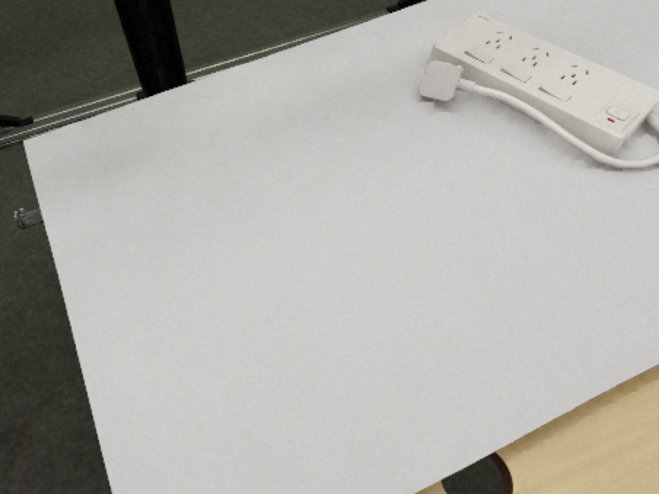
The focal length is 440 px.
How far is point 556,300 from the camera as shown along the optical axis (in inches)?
16.15

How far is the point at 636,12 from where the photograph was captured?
0.65m

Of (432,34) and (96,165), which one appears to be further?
(432,34)

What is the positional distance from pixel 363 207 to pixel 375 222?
0.79 inches

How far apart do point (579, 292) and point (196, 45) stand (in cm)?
162.3

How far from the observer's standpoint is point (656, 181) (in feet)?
1.63

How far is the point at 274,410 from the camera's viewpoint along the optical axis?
328mm

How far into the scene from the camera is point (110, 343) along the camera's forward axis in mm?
342

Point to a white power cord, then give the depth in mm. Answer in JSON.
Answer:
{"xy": [441, 76], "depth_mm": 524}

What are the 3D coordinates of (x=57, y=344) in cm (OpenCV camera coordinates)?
(-67.2, 24.1, 95.8)

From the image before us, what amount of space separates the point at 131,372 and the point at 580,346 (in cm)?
36.2

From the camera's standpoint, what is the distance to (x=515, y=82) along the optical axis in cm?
52.7

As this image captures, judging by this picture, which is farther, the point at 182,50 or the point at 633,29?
the point at 182,50

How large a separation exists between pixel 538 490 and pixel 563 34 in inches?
20.78

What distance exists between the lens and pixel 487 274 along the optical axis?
419 millimetres

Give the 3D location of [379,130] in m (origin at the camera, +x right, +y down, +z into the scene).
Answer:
(0.047, -0.123, 0.512)

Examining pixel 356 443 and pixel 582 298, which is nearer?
pixel 356 443

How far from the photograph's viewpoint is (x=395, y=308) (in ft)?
1.28
